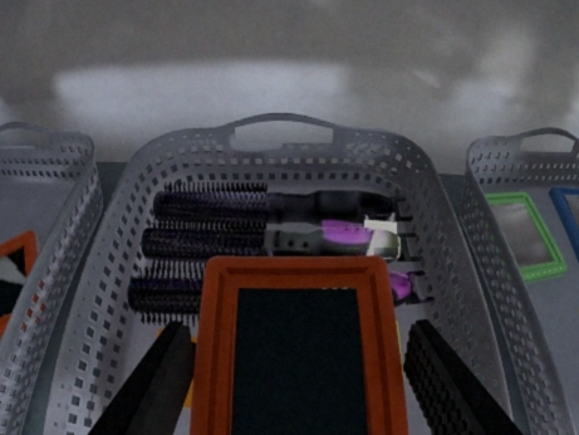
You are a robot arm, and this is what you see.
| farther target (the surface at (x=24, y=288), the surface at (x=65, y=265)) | surface at (x=65, y=265) |
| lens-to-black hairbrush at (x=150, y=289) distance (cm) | 24.5 |
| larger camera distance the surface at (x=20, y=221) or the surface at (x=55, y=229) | surface at (x=20, y=221) |
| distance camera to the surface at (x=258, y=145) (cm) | 32.1 |
